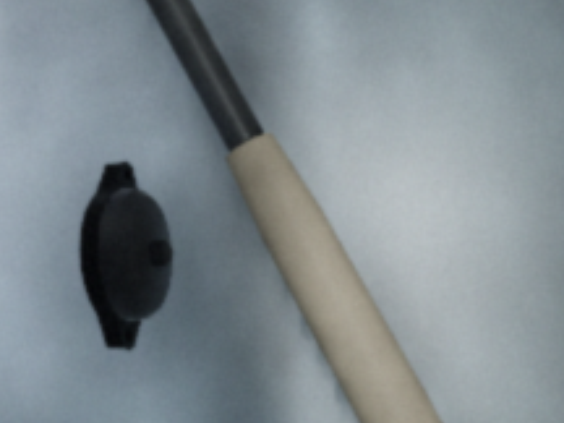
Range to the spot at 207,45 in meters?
0.149 m
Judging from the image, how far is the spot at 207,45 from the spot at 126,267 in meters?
0.037 m
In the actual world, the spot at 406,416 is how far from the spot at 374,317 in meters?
0.014 m
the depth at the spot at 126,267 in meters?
0.133 m
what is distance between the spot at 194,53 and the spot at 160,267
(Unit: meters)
0.032 m
